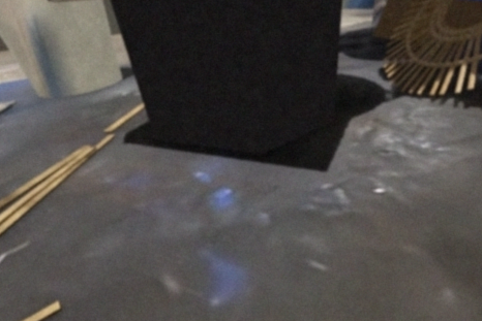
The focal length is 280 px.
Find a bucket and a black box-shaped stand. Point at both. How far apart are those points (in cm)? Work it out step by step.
Bucket: pixel (59, 62), depth ≈ 56.8 cm
Black box-shaped stand: pixel (226, 72), depth ≈ 25.8 cm
Offset across the image ≈ 39.0 cm
Depth offset = 56.8 - 25.8 = 31.0 cm
Straight-line distance = √(offset across the image² + depth offset²) = √(39.0² + 31.0²) = 49.8 cm
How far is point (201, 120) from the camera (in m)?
0.302
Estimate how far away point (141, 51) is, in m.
0.286
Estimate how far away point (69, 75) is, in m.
0.587
